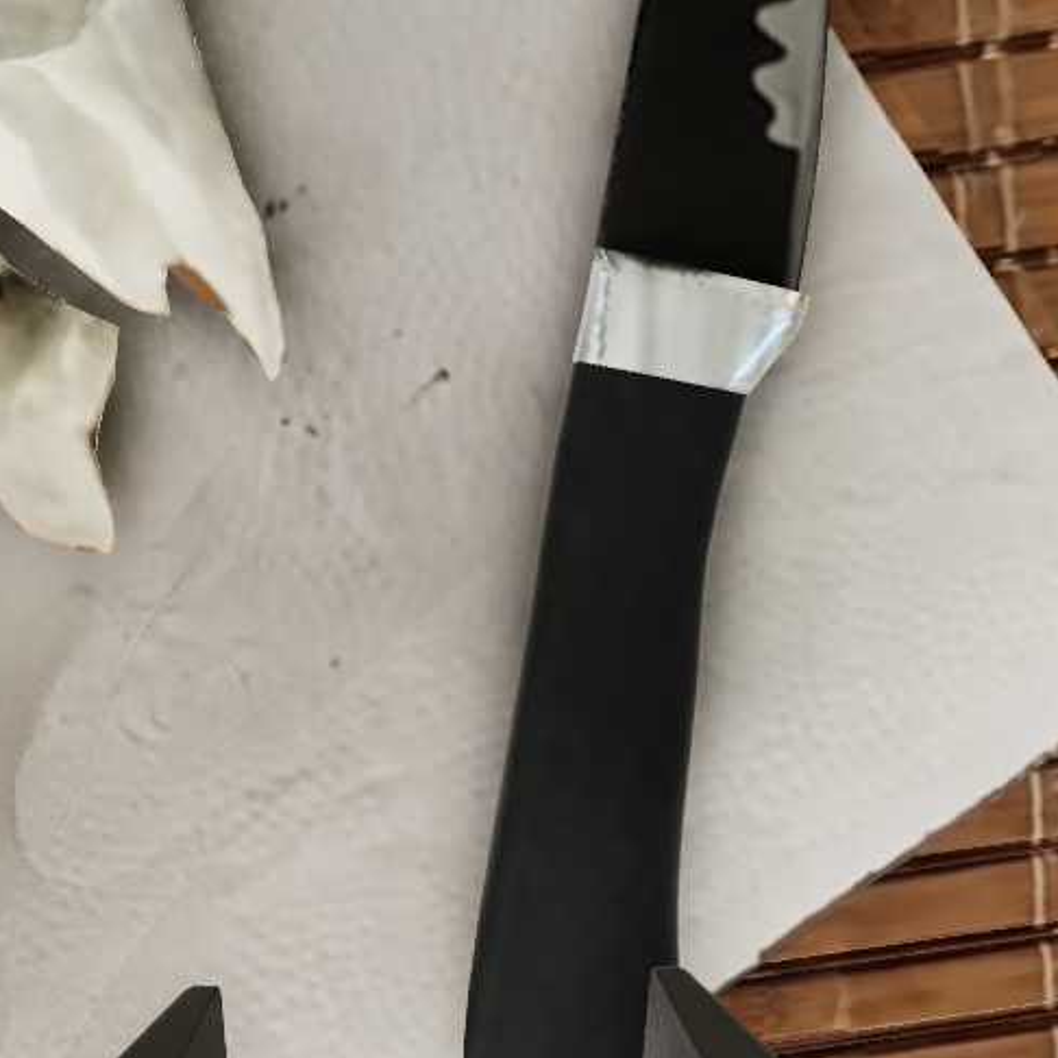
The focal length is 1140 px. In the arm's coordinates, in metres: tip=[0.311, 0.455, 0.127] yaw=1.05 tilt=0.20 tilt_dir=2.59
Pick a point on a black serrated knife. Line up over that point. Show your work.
Black serrated knife: at (547, 969)
Where the gripper would land: (431, 887)
Gap right in the picture: about 0.013 m
Gap up in the picture: about -0.006 m
Picture right, in the arm's axes = (cos(yaw), sin(yaw)) = (cos(1.05), sin(1.05)) = (0.498, 0.867)
Picture up, in the arm's axes = (-sin(yaw), cos(yaw)) = (-0.867, 0.498)
Move = gap right * picture right + gap up * picture up = 0.013 * (0.498, 0.867) + (-0.006) * (-0.867, 0.498) = (0.012, 0.008) m
Target = tip + move = (0.311, 0.455) + (0.012, 0.008) = (0.323, 0.463) m
Distance to move = sqrt(0.012^2 + 0.008^2) = 0.014 m
Lined up to begin with (within 0.02 m)? 0.014 < 0.02, so yes
